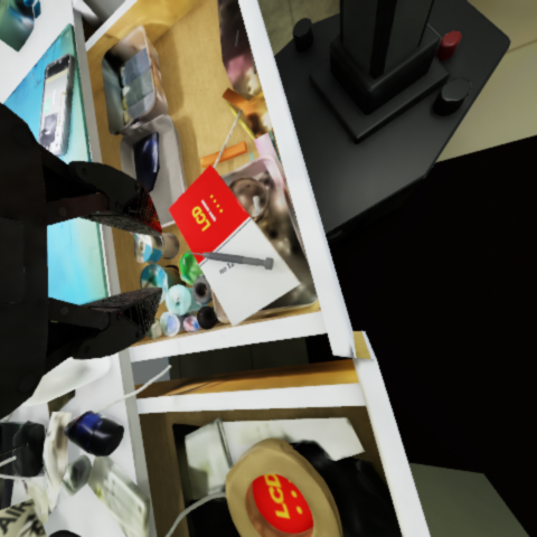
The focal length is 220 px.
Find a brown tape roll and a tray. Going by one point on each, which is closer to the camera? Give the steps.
Brown tape roll: at (241, 473), depth ~ 26.6 cm
Tray: at (114, 118), depth ~ 40.4 cm
Depths: 26.6 < 40.4
Closer: brown tape roll
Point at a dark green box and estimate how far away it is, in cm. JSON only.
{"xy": [16, 13], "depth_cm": 38.6}
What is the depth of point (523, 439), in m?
0.636
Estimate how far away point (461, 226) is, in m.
0.713
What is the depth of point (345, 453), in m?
0.233
